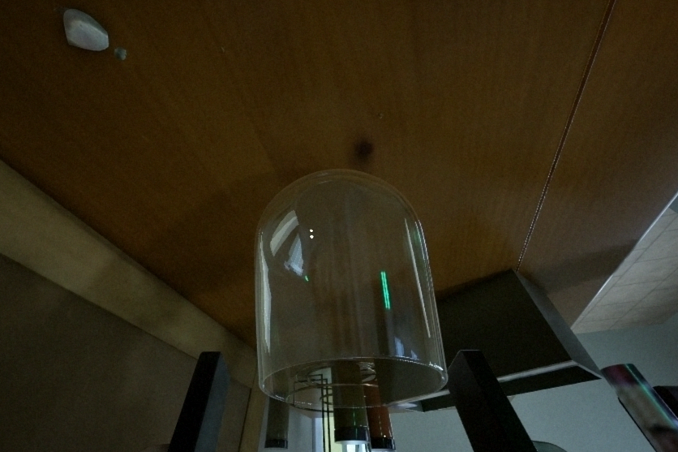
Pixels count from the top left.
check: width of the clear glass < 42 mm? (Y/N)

N

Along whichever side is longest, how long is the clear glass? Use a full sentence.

Tip to tip, the clear glass measures about 113 mm.

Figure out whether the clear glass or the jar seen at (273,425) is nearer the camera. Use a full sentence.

Measured from the camera, the closer of the jar seen at (273,425) and the clear glass is the clear glass.

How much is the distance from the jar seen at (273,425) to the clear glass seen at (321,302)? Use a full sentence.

The estimated distance from the clear glass seen at (321,302) to the jar seen at (273,425) is 531 mm.

